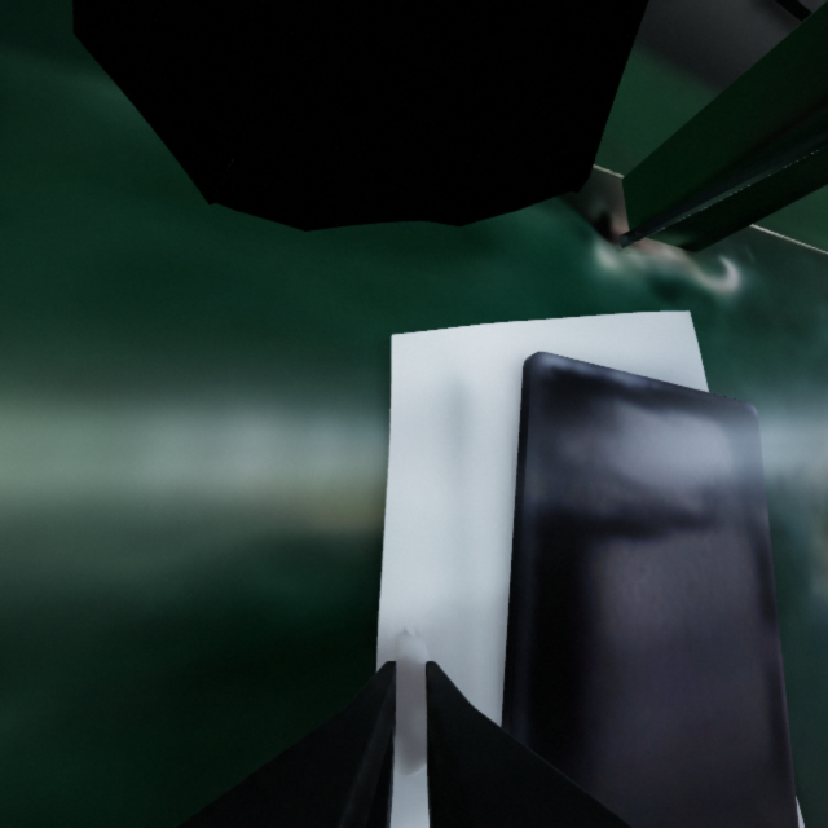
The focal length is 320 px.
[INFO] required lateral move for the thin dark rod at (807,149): right
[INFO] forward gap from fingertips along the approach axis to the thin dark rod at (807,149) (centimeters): 1.7
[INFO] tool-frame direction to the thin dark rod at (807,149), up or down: up
